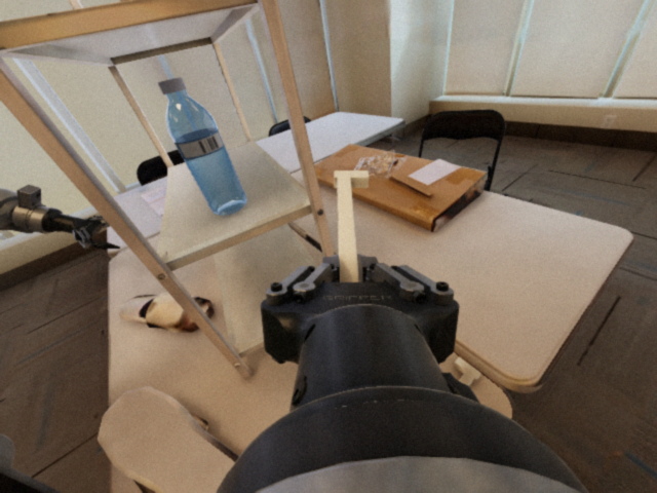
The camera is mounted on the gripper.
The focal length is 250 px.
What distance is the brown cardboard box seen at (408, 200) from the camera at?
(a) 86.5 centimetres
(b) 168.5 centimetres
a
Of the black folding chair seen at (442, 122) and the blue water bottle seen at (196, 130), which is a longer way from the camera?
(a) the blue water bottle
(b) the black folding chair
b
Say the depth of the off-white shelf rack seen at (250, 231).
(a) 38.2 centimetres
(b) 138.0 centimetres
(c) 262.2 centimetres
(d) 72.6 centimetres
a
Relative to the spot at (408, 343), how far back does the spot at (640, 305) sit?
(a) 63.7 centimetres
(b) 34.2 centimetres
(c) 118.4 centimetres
c
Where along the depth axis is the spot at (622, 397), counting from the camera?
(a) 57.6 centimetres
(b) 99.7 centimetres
b
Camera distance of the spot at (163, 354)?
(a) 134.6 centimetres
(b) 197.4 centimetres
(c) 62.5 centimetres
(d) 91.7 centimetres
c
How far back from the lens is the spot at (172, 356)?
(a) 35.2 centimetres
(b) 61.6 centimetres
b
